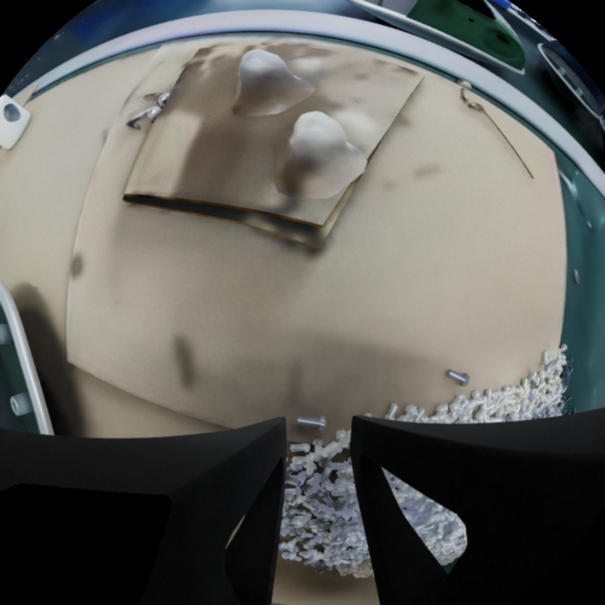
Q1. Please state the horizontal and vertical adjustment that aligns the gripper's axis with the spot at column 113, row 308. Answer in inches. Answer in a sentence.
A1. Aligning the claw with the spot at column 113, row 308 in the gripper's frame takes 3.4 inches left and 1.6 inches up.

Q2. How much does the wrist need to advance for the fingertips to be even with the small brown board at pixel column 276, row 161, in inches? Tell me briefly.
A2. 0.4 inches in the pointing direction.

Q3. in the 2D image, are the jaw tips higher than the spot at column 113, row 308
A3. No.

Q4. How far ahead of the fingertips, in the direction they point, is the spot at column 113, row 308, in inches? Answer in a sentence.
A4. I'd say 0.5 inches.

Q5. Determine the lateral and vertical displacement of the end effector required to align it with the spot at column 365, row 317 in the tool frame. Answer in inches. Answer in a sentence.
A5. It's 0.7 inches right and 1.5 inches up in the gripper's frame.

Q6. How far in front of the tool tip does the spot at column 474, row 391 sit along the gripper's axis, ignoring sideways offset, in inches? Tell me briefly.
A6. Still 0.4 inches.

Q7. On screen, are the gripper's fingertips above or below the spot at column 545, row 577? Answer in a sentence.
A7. The gripper's fingertips appear above the spot at column 545, row 577 in the picture.

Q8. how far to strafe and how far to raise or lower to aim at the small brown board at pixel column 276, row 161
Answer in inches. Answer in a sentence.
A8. Shift it 0.6 inches left and 3.7 inches up.

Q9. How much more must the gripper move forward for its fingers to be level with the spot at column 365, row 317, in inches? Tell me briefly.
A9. About 0.5 inches.

